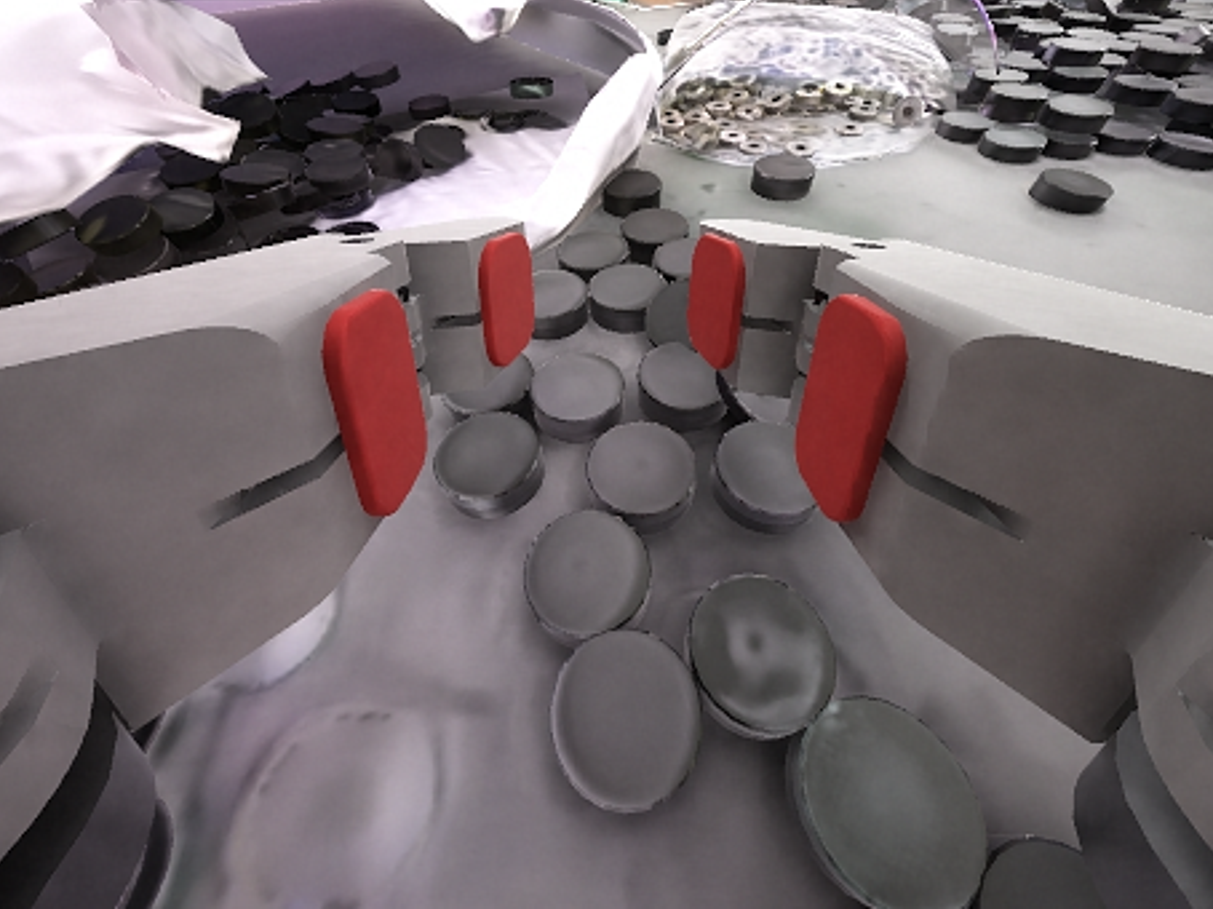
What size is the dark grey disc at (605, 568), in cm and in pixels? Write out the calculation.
True size ≈ 3.5 cm
Endpoints: (526, 597), (649, 553)
Size in the image = √((649 - 526)² + (597 - 553)²) = 131 px
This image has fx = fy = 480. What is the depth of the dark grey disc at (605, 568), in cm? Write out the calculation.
Distance = focal length · true size / size in the image = 480 · 3.5 / 131 = 12.8 cm
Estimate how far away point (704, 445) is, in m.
0.169
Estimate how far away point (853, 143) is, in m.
0.320
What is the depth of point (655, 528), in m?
0.145
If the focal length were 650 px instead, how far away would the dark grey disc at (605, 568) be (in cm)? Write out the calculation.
Distance = focal length · true size / size in the image = 650 · 3.5 / 131 = 17.4 cm
